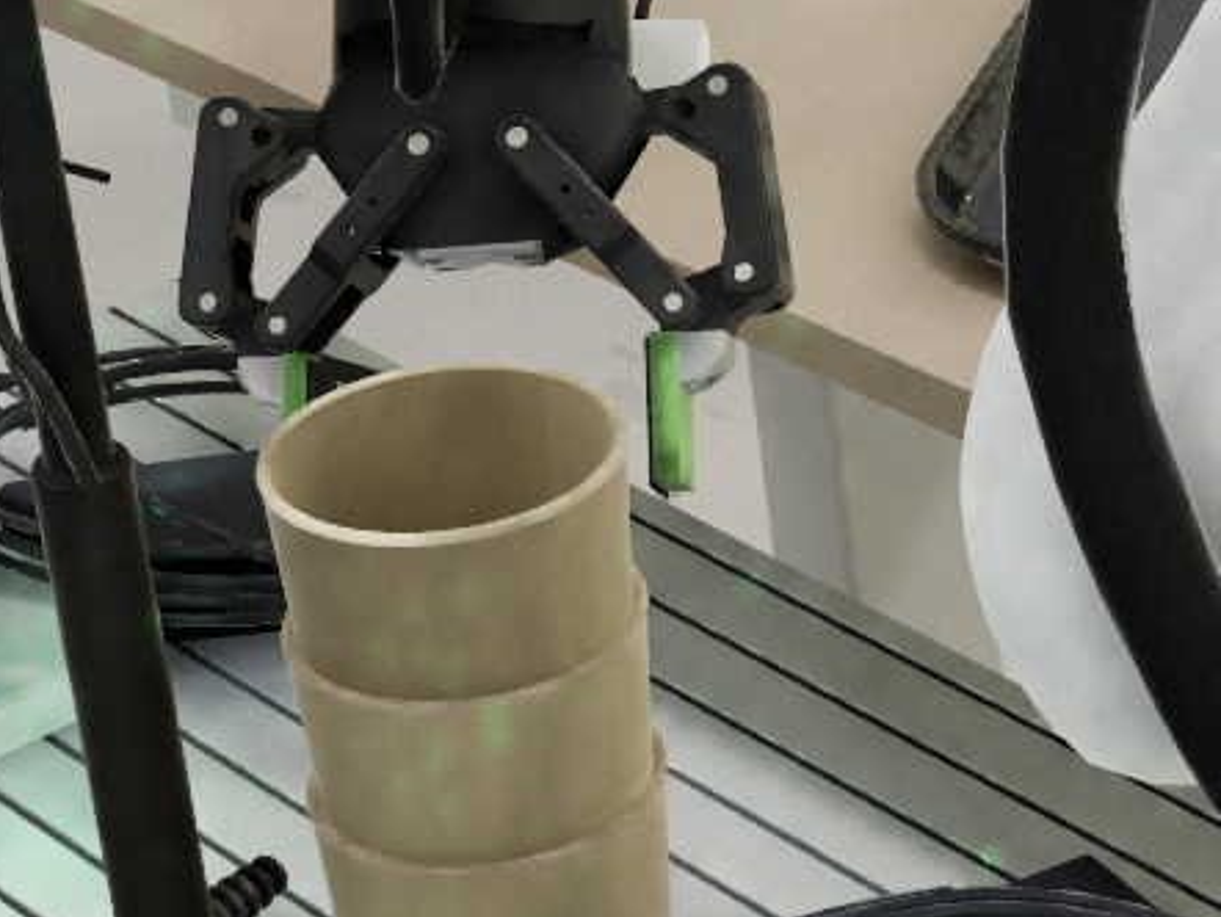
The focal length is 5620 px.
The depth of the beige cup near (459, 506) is 1.38 m.
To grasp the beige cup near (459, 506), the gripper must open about 0.08 m.
